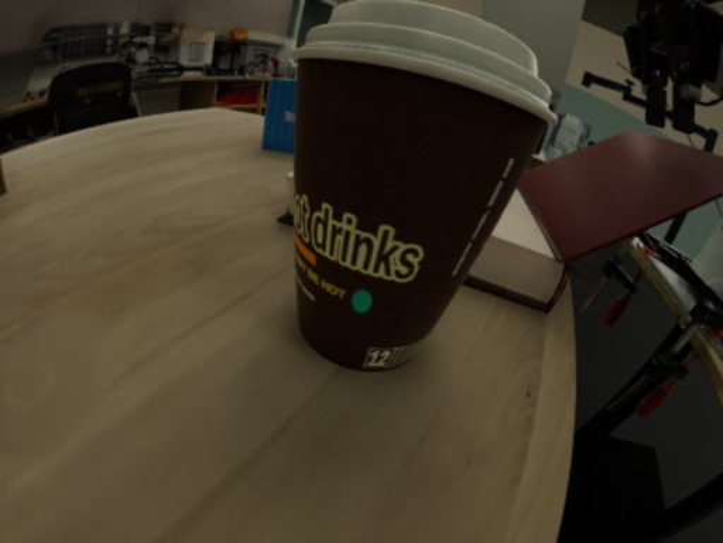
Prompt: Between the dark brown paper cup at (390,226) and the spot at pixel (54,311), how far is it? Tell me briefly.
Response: 16.2 cm or so.

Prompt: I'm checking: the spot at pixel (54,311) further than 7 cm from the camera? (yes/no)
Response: Yes.

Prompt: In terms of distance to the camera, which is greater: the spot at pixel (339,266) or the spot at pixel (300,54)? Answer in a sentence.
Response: It would be the spot at pixel (339,266).

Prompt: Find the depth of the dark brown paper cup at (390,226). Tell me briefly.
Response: Roughly 8.0 cm from the viewpoint.

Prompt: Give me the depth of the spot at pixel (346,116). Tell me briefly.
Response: 6.7 cm or so.

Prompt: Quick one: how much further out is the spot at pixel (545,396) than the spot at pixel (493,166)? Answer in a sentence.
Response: The spot at pixel (545,396) is 5.5 cm farther back.

